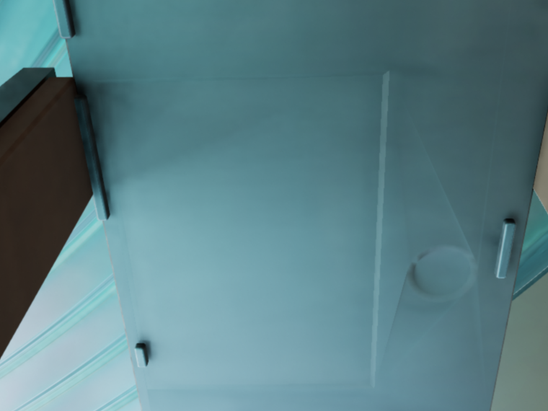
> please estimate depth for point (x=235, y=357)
It's roughly 10 centimetres from the lens.
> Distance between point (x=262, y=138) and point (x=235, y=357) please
Around 4 centimetres, point to point.
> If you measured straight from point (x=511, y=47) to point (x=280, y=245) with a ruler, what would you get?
~4 centimetres
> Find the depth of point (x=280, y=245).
Close to 9 centimetres.
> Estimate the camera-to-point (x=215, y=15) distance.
Point (x=215, y=15) sits about 8 centimetres away.
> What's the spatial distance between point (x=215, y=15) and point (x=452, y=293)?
Approximately 5 centimetres.
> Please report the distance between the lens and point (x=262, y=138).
Roughly 8 centimetres.
